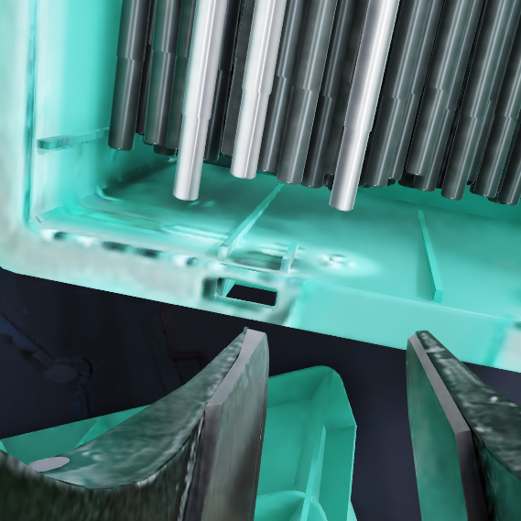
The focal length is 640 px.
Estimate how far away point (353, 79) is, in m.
0.230
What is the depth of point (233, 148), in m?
0.229
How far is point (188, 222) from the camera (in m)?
0.247
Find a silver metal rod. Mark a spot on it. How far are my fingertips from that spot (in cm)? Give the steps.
Where the fingertips would meet: pixel (333, 326), depth ≈ 14.4 cm
Silver metal rod: pixel (253, 77), depth ≈ 21.8 cm
Forward = object depth - fingertip depth = 21.8 - 14.4 = 7.4 cm
Right of the fingertips ≈ -2.7 cm
Down from the fingertips ≈ -7.8 cm
Distance = √(forward² + right² + down²) = √(7.4² + (-2.7)² + (-7.8)²) = 11.1 cm
